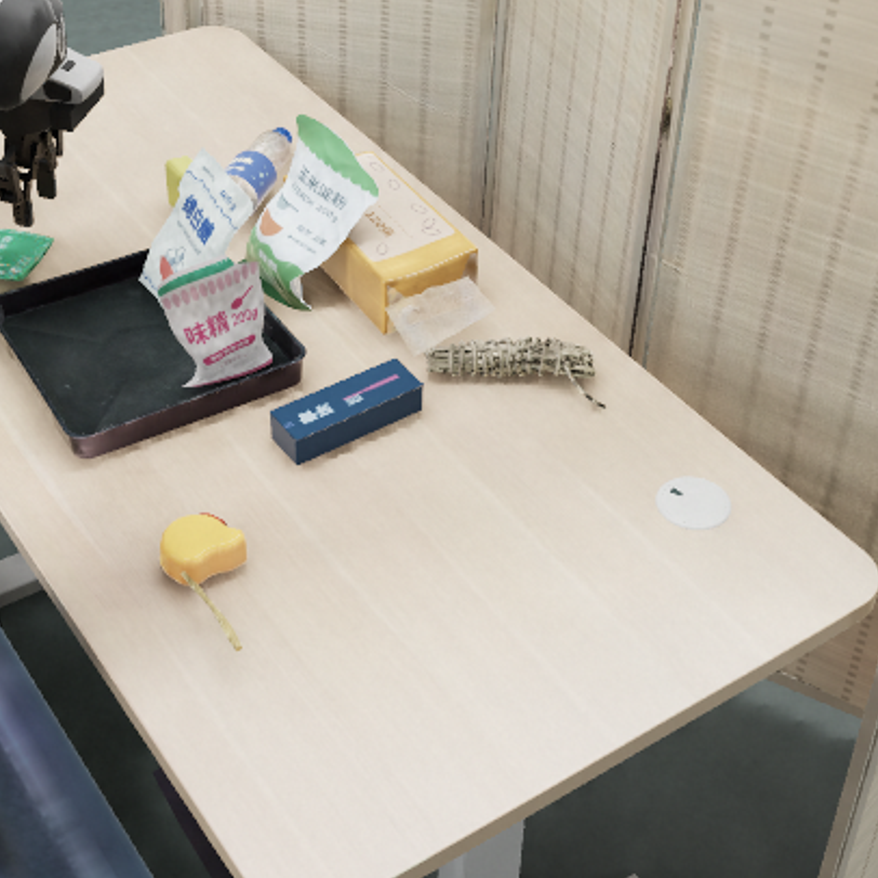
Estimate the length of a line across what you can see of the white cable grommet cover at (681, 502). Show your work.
Real span ~ 7.7 cm
Opposite edges: (655, 502), (730, 502)
Span in pixels = 730 - 655 = 75 px
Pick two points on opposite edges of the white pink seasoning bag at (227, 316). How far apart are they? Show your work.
Real span ~ 10.2 cm
Opposite edges: (173, 332), (263, 306)
Span in pixels = sqrt((263 - 173)**2 + (332 - 306)**2) = 94 px
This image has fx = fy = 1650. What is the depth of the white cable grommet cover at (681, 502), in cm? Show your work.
Depth = focal length * real span / span in pixels = 1650 * 7.7 / 75 = 169.4 cm
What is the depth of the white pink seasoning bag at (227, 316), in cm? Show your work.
Depth = focal length * real span / span in pixels = 1650 * 10.2 / 94 = 179.0 cm
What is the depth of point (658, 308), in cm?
217.7
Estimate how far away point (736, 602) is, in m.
1.595
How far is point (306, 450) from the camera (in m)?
1.716
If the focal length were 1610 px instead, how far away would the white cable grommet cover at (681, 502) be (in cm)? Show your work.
Depth = focal length * real span / span in pixels = 1610 * 7.7 / 75 = 165.3 cm
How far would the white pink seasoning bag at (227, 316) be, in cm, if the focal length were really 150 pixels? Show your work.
Depth = focal length * real span / span in pixels = 150 * 10.2 / 94 = 16.3 cm
